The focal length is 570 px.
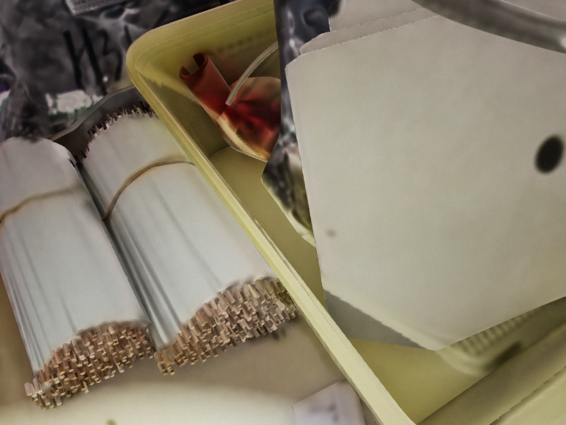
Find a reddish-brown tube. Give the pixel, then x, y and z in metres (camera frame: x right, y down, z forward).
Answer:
(207, 79), at (-0.034, -0.060, 0.255)

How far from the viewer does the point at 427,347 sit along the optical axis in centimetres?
22.5

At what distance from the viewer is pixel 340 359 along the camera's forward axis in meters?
0.17

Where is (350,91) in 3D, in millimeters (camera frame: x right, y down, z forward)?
(20, -35, 164)

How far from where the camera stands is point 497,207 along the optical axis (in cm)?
20.3

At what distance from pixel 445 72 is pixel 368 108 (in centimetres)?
2.6

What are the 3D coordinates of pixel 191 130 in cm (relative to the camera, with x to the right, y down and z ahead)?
(-4.5, -4.0, 27.9)

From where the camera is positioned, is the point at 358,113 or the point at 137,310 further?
the point at 137,310

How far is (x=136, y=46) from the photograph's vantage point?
0.813 feet

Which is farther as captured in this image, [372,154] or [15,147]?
[15,147]

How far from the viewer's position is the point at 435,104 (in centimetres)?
17.5

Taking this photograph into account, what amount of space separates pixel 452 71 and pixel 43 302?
0.16 meters

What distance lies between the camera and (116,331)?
0.683 feet

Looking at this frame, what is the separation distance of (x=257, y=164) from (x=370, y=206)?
0.12m

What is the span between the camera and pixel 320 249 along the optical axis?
0.19 metres

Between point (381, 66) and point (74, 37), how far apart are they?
0.573 ft

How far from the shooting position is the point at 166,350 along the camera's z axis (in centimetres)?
21.2

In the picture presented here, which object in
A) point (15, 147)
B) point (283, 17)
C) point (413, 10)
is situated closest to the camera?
point (413, 10)
